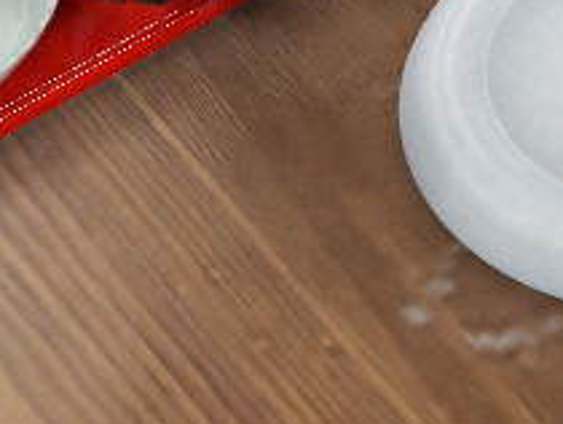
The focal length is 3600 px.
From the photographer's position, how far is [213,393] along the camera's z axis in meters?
1.277

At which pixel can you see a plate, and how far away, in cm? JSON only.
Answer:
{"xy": [521, 106], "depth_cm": 132.0}

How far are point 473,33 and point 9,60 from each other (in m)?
0.172

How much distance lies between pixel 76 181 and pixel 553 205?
179 mm

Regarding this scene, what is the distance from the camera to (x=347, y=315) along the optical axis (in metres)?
1.294

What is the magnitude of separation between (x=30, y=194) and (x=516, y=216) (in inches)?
7.13

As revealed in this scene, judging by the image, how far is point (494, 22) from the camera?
1343 mm

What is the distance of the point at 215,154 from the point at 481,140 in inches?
3.98

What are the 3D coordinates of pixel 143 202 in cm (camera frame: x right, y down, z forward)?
(-5.1, -0.3, 132.7)

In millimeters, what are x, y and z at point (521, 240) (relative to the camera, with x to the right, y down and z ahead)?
(86, 10, 1290)

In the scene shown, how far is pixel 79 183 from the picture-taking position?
1.333 meters

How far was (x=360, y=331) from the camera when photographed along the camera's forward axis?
1290 millimetres

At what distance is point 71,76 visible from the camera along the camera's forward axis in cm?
133.9

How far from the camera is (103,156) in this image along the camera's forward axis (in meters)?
1.340

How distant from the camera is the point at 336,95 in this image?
4.441 feet
